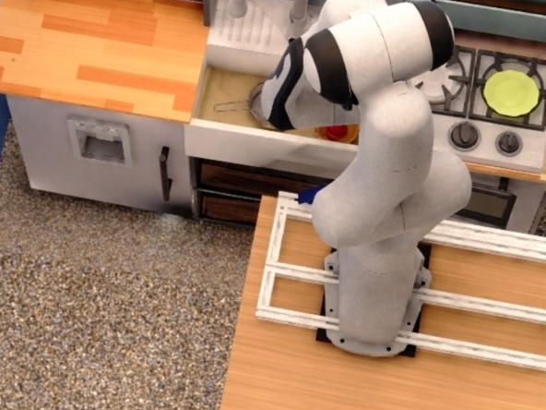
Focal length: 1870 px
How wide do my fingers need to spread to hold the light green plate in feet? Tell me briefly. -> About 0.3 ft.
